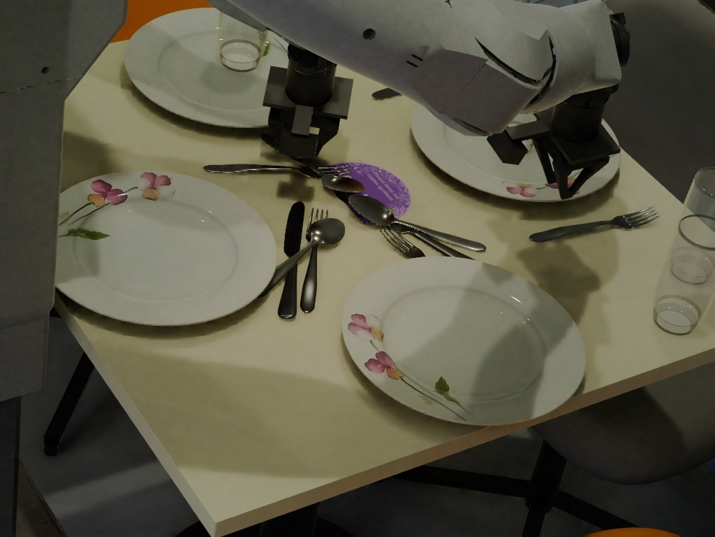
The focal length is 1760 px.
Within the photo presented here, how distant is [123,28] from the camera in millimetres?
2741

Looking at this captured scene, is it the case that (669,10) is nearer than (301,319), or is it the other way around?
(301,319)

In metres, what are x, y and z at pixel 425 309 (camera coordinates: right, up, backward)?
(0.077, -0.046, -1.982)

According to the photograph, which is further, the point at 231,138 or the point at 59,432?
the point at 59,432

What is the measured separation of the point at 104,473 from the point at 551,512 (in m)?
0.722

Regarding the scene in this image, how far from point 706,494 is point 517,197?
99.9cm

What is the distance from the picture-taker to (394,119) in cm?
228.3

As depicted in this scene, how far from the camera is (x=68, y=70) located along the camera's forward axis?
5.456 ft

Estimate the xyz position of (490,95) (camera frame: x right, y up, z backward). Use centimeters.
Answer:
(11.4, 14.8, -150.5)

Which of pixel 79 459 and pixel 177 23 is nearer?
pixel 177 23

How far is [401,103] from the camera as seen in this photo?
231.4cm

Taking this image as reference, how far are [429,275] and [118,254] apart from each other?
35.2 cm

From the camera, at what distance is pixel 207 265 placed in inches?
78.11

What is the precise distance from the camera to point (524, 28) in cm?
152.7

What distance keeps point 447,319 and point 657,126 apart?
27.97 inches

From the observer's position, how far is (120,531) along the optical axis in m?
2.690

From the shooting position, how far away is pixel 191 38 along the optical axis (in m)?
2.335
